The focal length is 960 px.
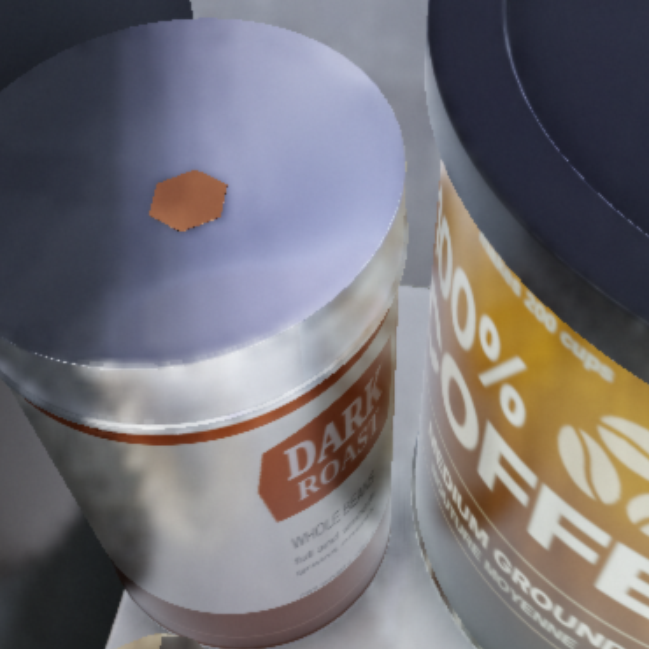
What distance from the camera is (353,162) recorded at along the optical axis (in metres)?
0.176

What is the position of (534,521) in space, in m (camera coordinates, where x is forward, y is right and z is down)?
(0.191, 0.041, 0.039)

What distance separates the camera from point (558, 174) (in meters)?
0.142

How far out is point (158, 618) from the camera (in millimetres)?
263

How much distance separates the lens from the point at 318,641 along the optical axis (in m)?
0.266

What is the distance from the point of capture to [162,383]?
0.503ft

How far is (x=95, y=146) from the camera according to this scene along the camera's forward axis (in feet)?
0.598

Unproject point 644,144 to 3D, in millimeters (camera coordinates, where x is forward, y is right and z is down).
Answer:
(148, 45, -25)

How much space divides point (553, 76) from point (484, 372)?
52mm

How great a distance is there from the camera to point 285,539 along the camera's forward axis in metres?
0.211

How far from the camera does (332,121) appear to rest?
182 millimetres

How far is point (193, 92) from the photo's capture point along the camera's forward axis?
0.190 m

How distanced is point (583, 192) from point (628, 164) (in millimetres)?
11

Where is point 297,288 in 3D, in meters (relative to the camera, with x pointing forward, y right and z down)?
(0.159, -0.005, -0.006)

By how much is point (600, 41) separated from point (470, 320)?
0.161 ft

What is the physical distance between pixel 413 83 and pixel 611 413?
0.734 feet
